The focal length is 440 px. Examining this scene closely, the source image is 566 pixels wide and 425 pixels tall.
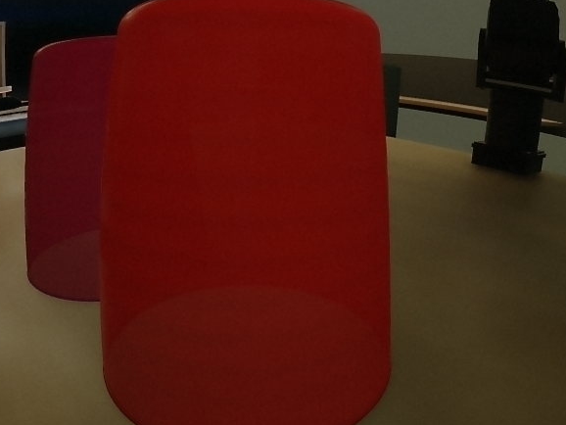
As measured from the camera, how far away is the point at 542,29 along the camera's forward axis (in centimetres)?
31.9

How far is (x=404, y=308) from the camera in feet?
0.441

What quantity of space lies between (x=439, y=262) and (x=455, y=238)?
3.6cm

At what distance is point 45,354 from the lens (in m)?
0.104

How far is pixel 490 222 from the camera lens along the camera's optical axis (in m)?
0.228

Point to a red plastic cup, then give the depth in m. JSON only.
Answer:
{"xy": [287, 328], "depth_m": 0.072}

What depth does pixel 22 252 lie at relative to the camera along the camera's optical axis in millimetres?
170

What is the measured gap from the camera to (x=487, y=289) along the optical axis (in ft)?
0.487

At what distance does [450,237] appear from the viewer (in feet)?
0.661

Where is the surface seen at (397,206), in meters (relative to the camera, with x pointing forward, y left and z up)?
(0.250, -0.067, 0.004)

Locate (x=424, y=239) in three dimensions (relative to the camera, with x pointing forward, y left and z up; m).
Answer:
(0.197, -0.066, -0.012)

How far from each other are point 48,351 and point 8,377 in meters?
0.015

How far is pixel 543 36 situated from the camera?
31.6 centimetres

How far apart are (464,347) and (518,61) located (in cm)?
33.0

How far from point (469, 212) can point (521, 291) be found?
0.106m
